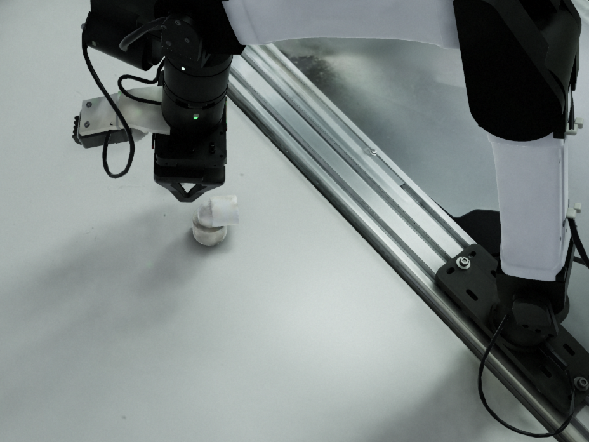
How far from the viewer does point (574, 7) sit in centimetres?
53.6

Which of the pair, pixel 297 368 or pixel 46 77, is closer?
pixel 297 368

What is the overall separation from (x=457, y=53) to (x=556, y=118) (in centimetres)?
56.9

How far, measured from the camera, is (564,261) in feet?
2.256

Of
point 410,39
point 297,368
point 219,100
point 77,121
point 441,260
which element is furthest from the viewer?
point 441,260

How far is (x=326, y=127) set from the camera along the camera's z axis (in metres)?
0.958

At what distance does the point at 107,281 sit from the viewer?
0.835 metres

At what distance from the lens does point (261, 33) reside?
1.869ft

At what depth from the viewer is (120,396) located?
2.528 feet

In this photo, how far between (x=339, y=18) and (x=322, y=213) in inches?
15.43

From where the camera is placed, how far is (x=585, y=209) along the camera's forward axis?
36.65 inches

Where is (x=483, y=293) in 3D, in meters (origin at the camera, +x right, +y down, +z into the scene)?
(0.207, 0.080, 0.833)

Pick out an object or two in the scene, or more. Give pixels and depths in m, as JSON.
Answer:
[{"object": "white pipe elbow", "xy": [212, 212], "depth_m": 0.827}]

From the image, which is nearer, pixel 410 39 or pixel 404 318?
pixel 410 39

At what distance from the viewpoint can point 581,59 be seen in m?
1.068

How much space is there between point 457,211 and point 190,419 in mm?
393

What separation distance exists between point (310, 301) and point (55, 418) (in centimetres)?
28.4

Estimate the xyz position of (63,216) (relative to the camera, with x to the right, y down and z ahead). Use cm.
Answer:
(-26.1, -0.5, 87.2)
